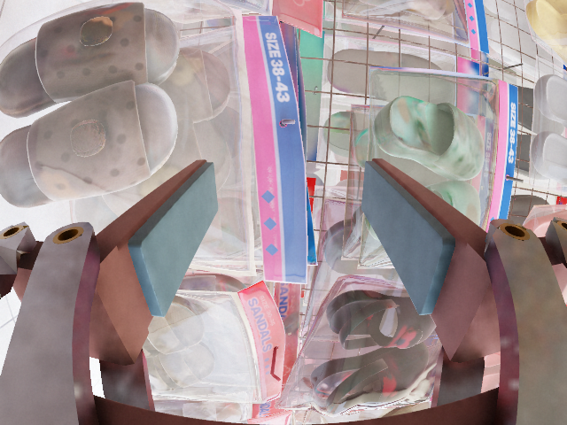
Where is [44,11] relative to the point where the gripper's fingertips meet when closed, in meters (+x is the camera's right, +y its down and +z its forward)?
(-0.583, -0.476, 0.274)

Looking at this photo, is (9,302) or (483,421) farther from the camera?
(9,302)

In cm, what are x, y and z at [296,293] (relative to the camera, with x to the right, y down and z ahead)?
(1.5, 9.7, 33.0)

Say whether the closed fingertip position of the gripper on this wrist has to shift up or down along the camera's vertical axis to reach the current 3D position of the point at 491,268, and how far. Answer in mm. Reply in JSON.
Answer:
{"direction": "down", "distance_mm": 20}

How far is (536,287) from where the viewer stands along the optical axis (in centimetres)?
2.3

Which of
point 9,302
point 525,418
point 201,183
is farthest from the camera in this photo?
point 9,302

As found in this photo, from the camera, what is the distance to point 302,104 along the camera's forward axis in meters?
0.330

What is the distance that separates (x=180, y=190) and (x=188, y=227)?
1.0 cm

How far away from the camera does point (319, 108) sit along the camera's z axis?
1.389 feet

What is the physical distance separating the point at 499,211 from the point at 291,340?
0.314 meters

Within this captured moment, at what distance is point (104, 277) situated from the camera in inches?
1.53

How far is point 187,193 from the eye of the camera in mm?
73

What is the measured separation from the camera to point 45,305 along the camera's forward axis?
0.073ft

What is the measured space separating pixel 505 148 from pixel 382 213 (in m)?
0.300

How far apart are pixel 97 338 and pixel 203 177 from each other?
0.194 ft

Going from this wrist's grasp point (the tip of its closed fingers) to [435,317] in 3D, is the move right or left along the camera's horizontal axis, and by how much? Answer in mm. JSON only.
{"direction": "right", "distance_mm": 30}

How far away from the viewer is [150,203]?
62mm

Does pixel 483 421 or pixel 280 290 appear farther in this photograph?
pixel 280 290

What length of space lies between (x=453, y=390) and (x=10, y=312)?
0.786 m

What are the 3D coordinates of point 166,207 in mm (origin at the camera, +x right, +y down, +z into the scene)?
(-27, -1, 62)

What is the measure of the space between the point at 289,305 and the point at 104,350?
12.02 inches

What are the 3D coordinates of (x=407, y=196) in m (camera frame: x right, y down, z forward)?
(0.031, -0.004, 0.066)

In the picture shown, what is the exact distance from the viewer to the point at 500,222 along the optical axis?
0.039m

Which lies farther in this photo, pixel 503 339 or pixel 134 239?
pixel 134 239

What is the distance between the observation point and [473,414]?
16mm

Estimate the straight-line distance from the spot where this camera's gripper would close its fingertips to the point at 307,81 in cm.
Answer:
36.4

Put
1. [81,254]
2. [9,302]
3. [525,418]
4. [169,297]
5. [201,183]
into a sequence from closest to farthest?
[525,418], [81,254], [169,297], [201,183], [9,302]
